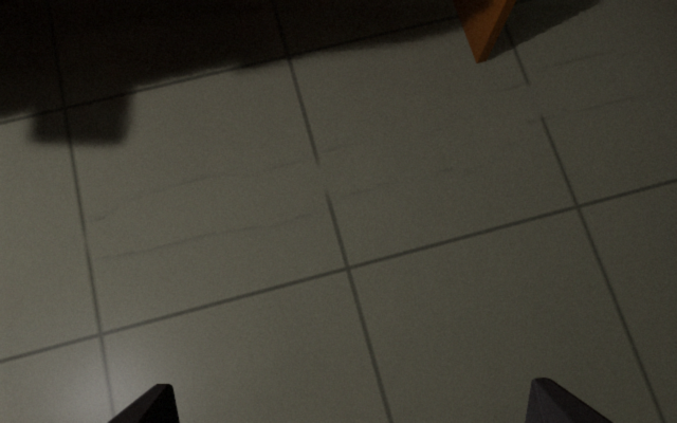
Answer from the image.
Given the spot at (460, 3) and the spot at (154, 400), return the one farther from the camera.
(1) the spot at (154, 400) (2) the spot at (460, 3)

2

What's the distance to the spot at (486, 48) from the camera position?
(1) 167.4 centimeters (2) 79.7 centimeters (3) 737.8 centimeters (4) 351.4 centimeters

2

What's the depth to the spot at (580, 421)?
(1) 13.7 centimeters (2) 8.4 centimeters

2

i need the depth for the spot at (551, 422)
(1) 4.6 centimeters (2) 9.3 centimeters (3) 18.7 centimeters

2

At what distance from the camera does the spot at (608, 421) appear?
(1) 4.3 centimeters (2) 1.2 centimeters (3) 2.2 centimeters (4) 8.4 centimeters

4

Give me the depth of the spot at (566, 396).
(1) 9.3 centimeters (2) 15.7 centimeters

1

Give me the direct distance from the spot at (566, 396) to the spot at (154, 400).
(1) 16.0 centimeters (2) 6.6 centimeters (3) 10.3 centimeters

2

